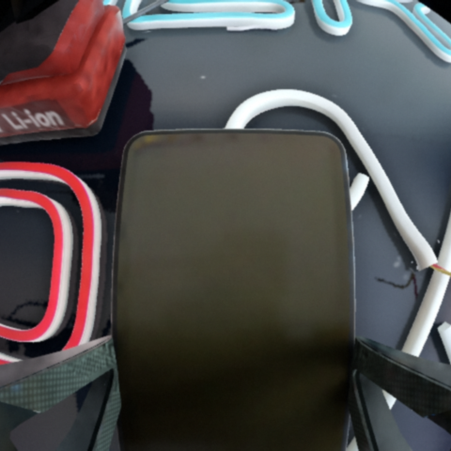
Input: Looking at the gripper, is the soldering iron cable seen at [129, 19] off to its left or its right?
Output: My answer: left.
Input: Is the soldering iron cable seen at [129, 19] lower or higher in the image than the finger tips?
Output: In the image, the soldering iron cable seen at [129, 19] appears higher than the finger tips.
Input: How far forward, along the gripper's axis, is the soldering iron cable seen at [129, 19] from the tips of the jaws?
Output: About 97 mm, forward only.
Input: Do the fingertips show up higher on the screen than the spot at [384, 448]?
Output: Yes.
